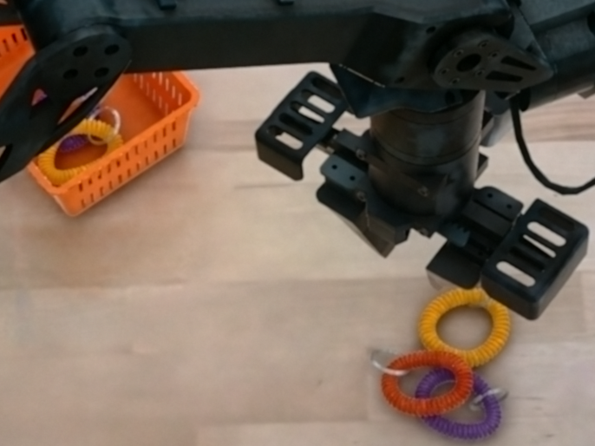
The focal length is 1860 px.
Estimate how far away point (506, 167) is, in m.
1.167
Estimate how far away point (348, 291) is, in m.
1.129
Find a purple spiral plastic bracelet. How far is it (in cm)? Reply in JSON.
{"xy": [457, 429], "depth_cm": 107.6}
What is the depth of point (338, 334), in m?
1.114
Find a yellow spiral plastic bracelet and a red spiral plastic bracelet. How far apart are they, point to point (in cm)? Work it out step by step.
Yellow spiral plastic bracelet: pixel (499, 323), depth ≈ 110.2 cm
Red spiral plastic bracelet: pixel (435, 356), depth ≈ 108.7 cm
Difference in the image plane ≈ 4.3 cm
Depth difference = 110.2 − 108.7 = 1.5 cm
Straight-line distance = √(difference in the image plane² + depth difference²) = √(4.3² + 1.5²) = 4.6 cm
